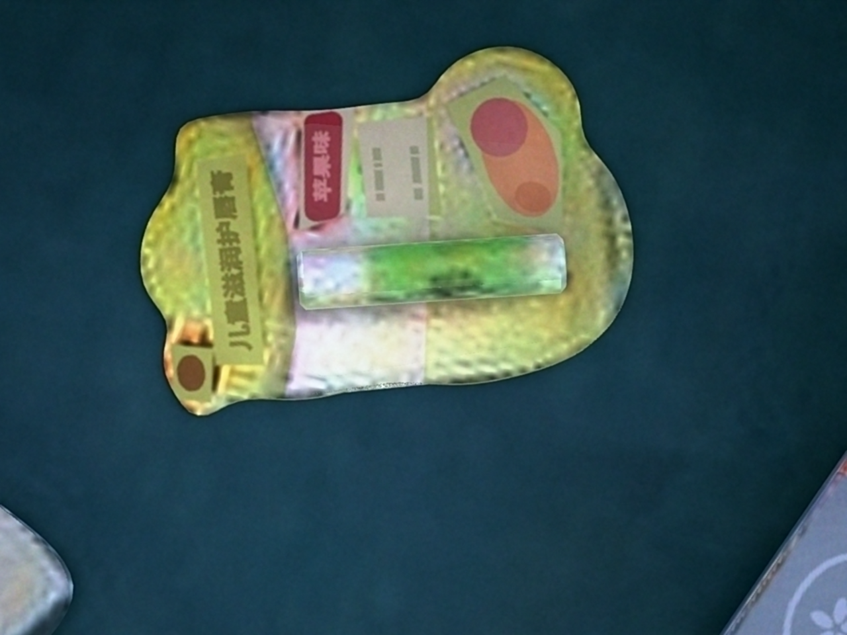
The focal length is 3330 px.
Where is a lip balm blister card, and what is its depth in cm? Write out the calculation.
Location: (433, 196)
Endpoints: (150, 297), (617, 184)
Apparent span = √((617 − 150)² + (297 − 184)²) = 480 px
True span ≈ 13.0 cm
Depth = focal length × true span / apparent span = 3330 × 13.0 / 480 = 90.2 cm
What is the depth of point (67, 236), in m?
0.90
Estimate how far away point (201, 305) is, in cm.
89.7
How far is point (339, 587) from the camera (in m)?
0.89
